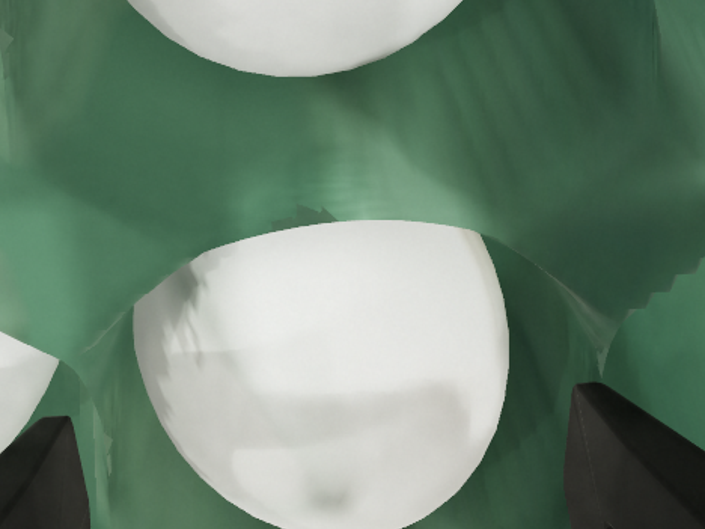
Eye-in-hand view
How long would a straight line from the surface at (79, 181) to the surface at (362, 119) be?
3.1 cm
Estimate the distance from the camera to the surface at (570, 56).
10.1 cm
Where along the depth axis is the surface at (79, 181), counting from the camera?
9.4 cm
The surface at (166, 294) is how far from the surface at (305, 55)?
3.3 cm
Estimate the camera's range to the surface at (166, 294).
11.9 cm
dist the surface at (67, 205) to the surface at (356, 26)?
2.9 cm
So how far away from us is the surface at (305, 55) in this picture?
9.9 cm
Compute the depth of the surface at (362, 119) in camera coordinates.
11.2 cm
